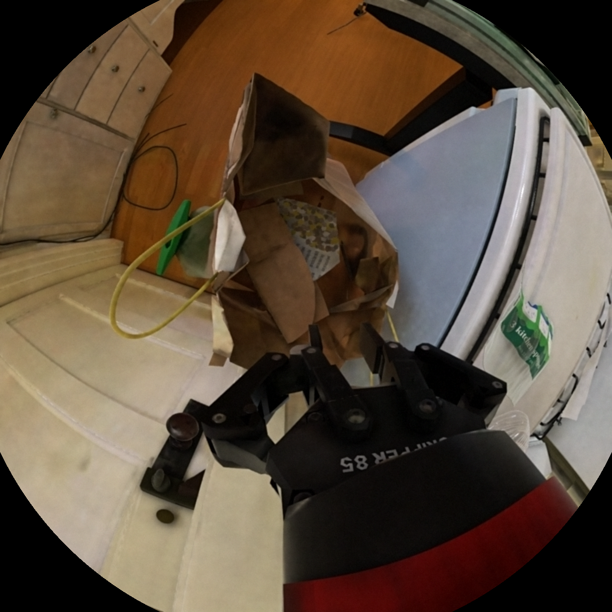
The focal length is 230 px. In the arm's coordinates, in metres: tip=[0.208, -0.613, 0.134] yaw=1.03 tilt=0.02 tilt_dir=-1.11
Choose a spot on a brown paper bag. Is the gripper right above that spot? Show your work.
Brown paper bag: pixel (274, 257)
Spot straight below the gripper: (316, 278)
Offset right in the image ~ -0.059 m
Offset up in the image ~ 0.036 m
Image right, in the arm's axes = (cos(yaw), sin(yaw)) = (cos(1.03), sin(1.03)) = (0.515, 0.857)
Image up, in the arm's axes = (-sin(yaw), cos(yaw)) = (-0.857, 0.515)
Move = offset right * image right + offset up * image up = -0.059 * (0.515, 0.857) + 0.036 * (-0.857, 0.515) = (-0.061, -0.032) m
New position = tip + move = (0.208, -0.613) + (-0.061, -0.032) = (0.147, -0.645) m
Length of the move = sqrt((-0.061)**2 + (-0.032)**2) = 0.069 m
Lined up (within 0.02 m)? 0.069 >= 0.02, so no
